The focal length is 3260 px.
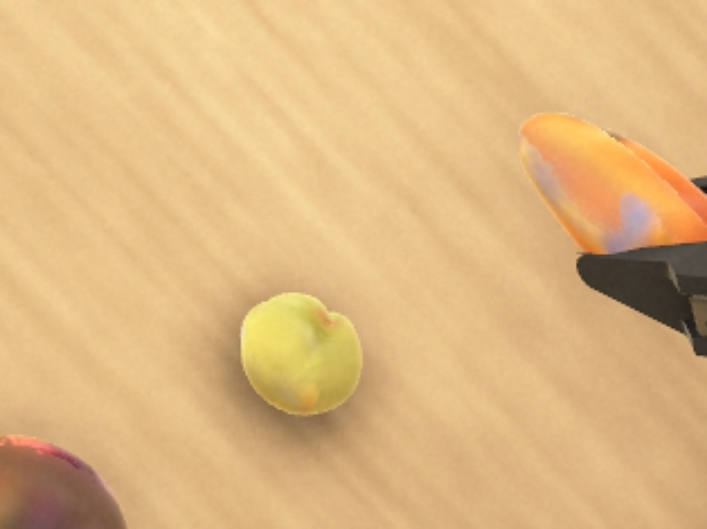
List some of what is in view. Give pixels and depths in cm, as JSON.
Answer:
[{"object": "yellow pepper", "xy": [278, 350], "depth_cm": 69.7}, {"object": "orange pepper", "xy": [645, 210], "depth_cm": 67.8}]

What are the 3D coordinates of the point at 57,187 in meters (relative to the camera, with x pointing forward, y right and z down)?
(0.727, -0.066, -0.017)

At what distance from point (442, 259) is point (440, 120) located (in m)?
0.037

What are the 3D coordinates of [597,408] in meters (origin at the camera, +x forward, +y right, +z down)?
(0.744, 0.056, 0.033)

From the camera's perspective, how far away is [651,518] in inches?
28.98

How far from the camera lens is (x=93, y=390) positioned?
2.323ft

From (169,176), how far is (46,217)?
0.104 feet

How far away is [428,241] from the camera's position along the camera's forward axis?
29.53 inches

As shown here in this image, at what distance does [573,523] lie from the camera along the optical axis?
730mm

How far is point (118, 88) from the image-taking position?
2.437 feet

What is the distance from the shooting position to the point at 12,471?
25.72 inches

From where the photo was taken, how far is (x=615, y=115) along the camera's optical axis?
0.781 meters

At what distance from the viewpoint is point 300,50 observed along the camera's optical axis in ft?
2.500

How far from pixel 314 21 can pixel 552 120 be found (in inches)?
3.66
